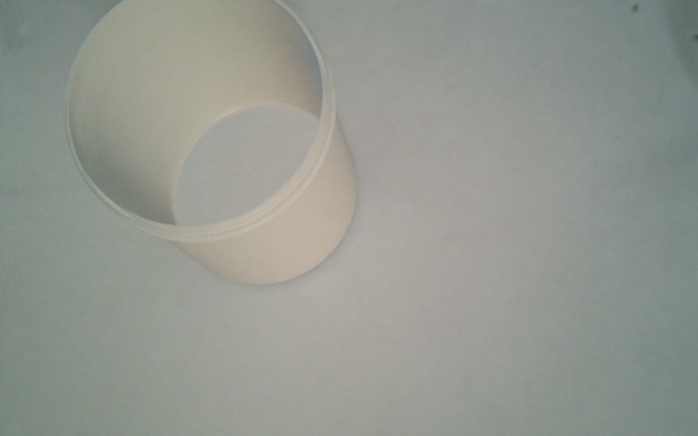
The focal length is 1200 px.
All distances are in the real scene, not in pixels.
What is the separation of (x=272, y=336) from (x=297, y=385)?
0.085 feet

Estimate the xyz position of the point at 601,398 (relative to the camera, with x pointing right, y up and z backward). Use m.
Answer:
(0.113, -0.081, -0.534)

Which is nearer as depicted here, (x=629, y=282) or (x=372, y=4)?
(x=629, y=282)

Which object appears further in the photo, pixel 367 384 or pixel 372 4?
pixel 372 4

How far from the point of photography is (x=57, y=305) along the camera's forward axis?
57.3 cm

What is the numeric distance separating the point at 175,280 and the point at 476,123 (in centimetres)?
16.2

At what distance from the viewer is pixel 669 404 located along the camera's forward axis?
20.88 inches

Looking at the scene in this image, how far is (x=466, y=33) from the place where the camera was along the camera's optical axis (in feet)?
1.903

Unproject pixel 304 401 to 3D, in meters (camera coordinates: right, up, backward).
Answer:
(-0.021, -0.084, -0.549)

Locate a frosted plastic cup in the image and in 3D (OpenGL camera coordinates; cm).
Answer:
(183, 128), at (-7.8, 4.2, -56.2)

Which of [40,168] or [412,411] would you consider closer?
[412,411]

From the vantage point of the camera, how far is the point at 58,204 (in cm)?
58.4

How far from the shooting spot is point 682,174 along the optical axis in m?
0.553

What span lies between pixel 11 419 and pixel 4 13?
0.206 m

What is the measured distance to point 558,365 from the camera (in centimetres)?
54.0

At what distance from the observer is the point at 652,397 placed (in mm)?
532

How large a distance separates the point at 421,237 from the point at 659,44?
146 millimetres

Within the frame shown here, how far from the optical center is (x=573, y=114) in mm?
565
